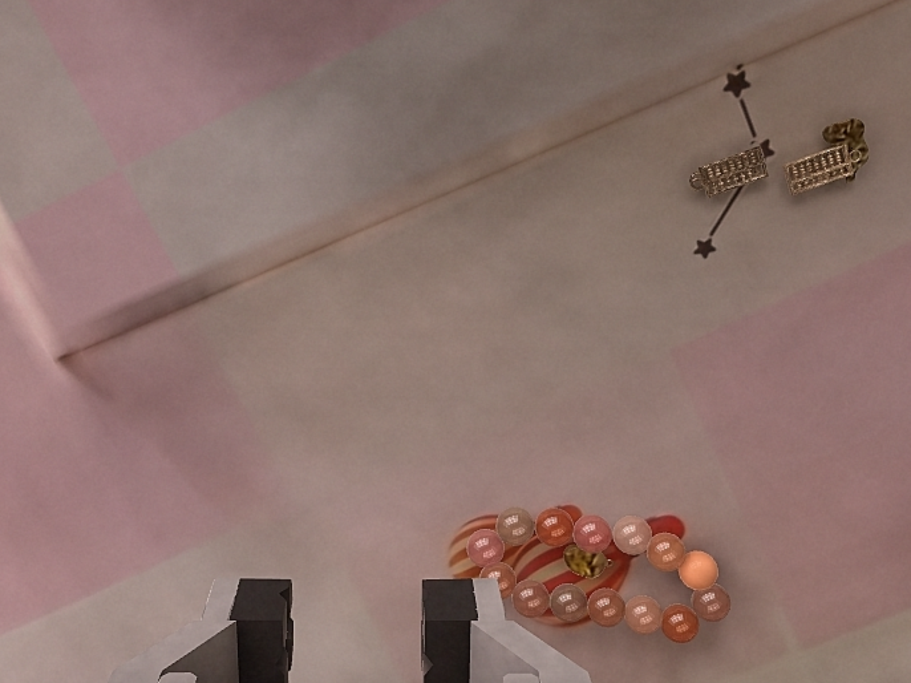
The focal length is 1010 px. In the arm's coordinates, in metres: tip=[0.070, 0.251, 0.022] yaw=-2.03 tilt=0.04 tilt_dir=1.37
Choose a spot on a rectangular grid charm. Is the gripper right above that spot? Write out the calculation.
Rectangular grid charm: at (705, 185)
Where the gripper would land: (378, 442)
Offset right in the image ≈ 0.082 m
Offset up in the image ≈ 0.071 m
Image right, in the arm's axes = (cos(yaw), sin(yaw)) = (cos(-2.03), sin(-2.03)) = (-0.443, -0.896)
Image up, in the arm's axes = (-sin(yaw), cos(yaw)) = (0.896, -0.443)
Move = offset right × image right + offset up × image up = 0.082 × (-0.443, -0.896) + 0.071 × (0.896, -0.443) = (0.027, -0.105) m
Goal = tip + move = (0.070, 0.251) + (0.027, -0.105) = (0.097, 0.146) m
Length of the move = √(0.027² + (-0.105)²) = 0.108 m
Lined up (within 0.02 m)? 0.108 ≥ 0.02, so no
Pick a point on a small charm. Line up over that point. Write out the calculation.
Small charm: at (837, 137)
Where the gripper would land: (378, 442)
Offset right in the image ≈ 0.113 m
Offset up in the image ≈ 0.083 m
Image right, in the arm's axes = (cos(yaw), sin(yaw)) = (cos(-2.03), sin(-2.03)) = (-0.443, -0.896)
Image up, in the arm's axes = (-sin(yaw), cos(yaw)) = (0.896, -0.443)
Move = offset right × image right + offset up × image up = 0.113 × (-0.443, -0.896) + 0.083 × (0.896, -0.443) = (0.024, -0.138) m
Goal = tip + move = (0.070, 0.251) + (0.024, -0.138) = (0.094, 0.113) m
Length of the move = √(0.024² + (-0.138)²) = 0.140 m
Lined up before the move (within 0.02 m)? 0.140 ≥ 0.02, so no
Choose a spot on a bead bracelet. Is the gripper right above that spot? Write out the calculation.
Bead bracelet: at (664, 556)
Where the gripper would land: (378, 442)
Offset right in the image ≈ 0.077 m
Offset up in the image ≈ -0.028 m
Image right, in the arm's axes = (cos(yaw), sin(yaw)) = (cos(-2.03), sin(-2.03)) = (-0.443, -0.896)
Image up, in the arm's axes = (-sin(yaw), cos(yaw)) = (0.896, -0.443)
Move = offset right × image right + offset up × image up = 0.077 × (-0.443, -0.896) + (-0.028) × (0.896, -0.443) = (-0.059, -0.057) m
Goal = tip + move = (0.070, 0.251) + (-0.059, -0.057) = (0.011, 0.194) m
Length of the move = √((-0.059)² + (-0.057)²) = 0.082 m
Lined up (within 0.02 m)? 0.082 ≥ 0.02, so no
